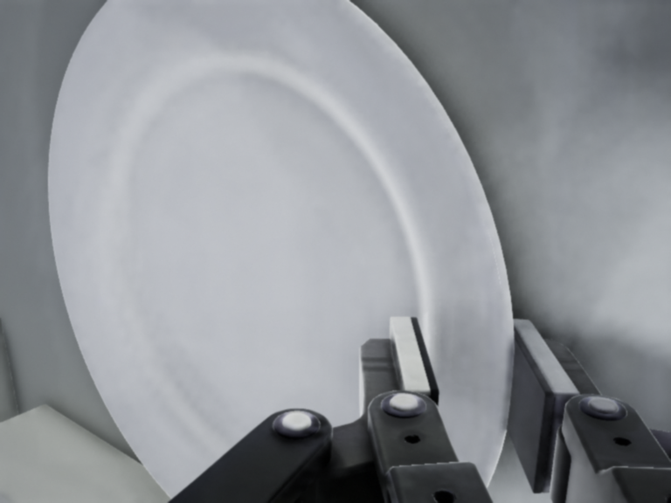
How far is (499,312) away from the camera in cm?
14.4

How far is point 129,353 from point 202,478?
0.558 feet

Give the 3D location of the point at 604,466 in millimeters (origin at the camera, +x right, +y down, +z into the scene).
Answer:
(40, 32, 101)

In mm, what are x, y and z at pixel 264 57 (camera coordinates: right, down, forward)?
(-19, -52, 181)

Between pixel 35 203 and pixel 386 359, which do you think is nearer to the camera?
pixel 386 359

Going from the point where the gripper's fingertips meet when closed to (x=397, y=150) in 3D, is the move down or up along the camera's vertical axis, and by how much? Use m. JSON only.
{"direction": "up", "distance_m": 0.048}

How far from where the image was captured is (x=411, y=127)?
0.491 feet

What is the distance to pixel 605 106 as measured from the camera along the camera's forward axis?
14.1 cm

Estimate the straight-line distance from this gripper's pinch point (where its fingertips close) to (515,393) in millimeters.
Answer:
21

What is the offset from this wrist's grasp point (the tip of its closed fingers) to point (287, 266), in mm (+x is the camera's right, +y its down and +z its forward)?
(-43, -20, 42)

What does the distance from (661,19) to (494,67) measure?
3.6cm

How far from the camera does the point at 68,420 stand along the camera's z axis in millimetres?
332

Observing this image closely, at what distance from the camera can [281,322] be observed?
213 millimetres

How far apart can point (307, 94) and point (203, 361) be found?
111 mm

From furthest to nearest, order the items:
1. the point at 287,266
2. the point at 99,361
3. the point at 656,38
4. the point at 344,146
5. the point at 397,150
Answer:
the point at 99,361 → the point at 287,266 → the point at 344,146 → the point at 397,150 → the point at 656,38

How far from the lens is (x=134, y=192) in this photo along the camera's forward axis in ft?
0.799

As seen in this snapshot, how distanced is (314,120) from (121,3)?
7.1cm

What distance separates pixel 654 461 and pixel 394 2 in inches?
4.61

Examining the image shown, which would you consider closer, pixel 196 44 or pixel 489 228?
pixel 489 228

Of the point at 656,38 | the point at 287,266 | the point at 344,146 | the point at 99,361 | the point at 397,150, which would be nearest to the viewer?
the point at 656,38

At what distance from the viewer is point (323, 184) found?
0.188 metres

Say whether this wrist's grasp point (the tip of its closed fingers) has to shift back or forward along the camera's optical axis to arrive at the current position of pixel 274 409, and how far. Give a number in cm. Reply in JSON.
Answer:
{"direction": "forward", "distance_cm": 6.2}

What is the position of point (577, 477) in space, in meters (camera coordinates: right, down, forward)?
(0.039, 0.036, 0.109)

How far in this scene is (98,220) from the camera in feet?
0.818

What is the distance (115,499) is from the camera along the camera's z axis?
27.6cm

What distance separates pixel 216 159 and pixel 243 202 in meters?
0.017

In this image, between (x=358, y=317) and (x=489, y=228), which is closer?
(x=489, y=228)
